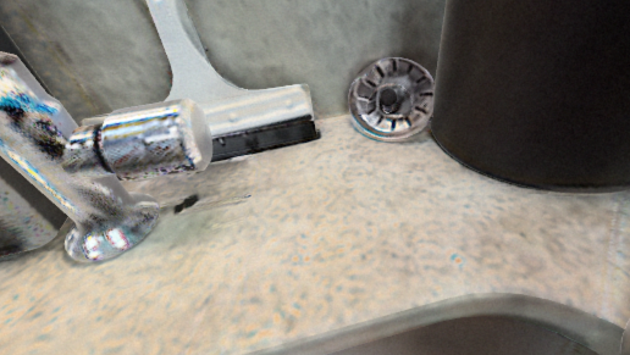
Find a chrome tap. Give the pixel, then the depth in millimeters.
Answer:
(36, 143), 118 millimeters

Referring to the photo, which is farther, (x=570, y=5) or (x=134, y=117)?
(x=134, y=117)

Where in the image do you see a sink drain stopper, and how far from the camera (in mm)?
(386,114), 203 mm

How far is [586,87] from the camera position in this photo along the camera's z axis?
101 millimetres

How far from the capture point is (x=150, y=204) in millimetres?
167

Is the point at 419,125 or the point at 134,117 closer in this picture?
the point at 134,117

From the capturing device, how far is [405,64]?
191 mm

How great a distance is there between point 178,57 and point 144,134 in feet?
0.262

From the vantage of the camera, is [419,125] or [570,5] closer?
[570,5]

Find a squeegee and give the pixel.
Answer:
(254,116)

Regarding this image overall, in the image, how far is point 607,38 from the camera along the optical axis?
9.0 centimetres

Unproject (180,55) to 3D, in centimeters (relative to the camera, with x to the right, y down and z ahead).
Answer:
(-7.9, -7.5, 17.5)

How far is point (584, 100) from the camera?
0.105 meters

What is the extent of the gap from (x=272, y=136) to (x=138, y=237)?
0.099 meters

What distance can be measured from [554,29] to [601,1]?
1.4 cm

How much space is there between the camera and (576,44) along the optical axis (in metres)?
0.095

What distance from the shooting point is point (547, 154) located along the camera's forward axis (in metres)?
0.125

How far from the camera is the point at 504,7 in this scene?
4.16 inches

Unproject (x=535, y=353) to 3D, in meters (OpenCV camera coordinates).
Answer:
(0.107, 0.083, 0.130)

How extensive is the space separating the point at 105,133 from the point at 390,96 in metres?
0.156
